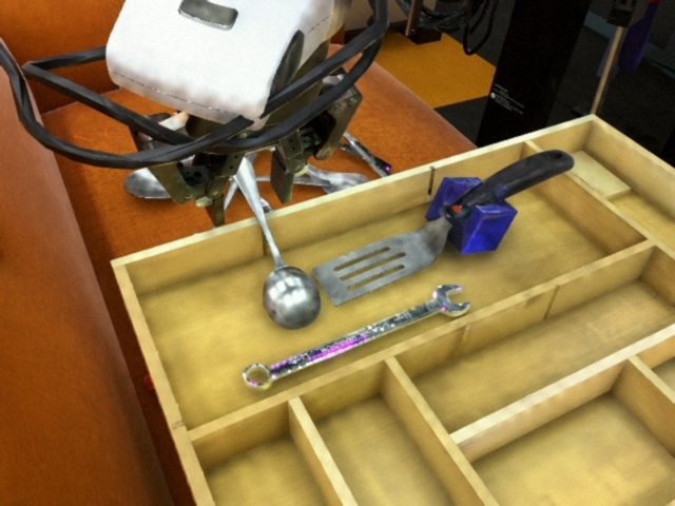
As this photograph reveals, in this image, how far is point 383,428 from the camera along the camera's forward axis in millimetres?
370

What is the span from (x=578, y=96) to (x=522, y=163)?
159.2 centimetres

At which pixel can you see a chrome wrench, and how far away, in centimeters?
[313, 353], 40.2 centimeters

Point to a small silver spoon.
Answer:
(293, 286)

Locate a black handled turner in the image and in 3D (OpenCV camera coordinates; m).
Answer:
(480, 222), at (0.104, -0.022, 0.448)

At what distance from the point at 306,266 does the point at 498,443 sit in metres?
0.190

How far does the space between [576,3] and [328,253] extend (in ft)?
1.651

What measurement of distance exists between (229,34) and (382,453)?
9.71 inches

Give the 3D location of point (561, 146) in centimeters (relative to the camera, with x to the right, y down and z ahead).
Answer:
(20.7, -9.9, 56.7)

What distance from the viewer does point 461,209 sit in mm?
463

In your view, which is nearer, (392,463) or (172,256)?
(392,463)

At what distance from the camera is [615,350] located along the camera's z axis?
417 mm

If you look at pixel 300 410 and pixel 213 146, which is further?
pixel 300 410

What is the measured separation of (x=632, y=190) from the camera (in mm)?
546

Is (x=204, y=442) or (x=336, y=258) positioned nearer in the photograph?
(x=204, y=442)

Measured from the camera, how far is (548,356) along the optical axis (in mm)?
412

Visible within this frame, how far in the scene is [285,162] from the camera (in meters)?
0.410

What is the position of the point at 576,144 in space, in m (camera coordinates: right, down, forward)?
(0.225, -0.102, 0.577)

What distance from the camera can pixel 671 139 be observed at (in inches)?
59.72

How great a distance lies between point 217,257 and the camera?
0.453m
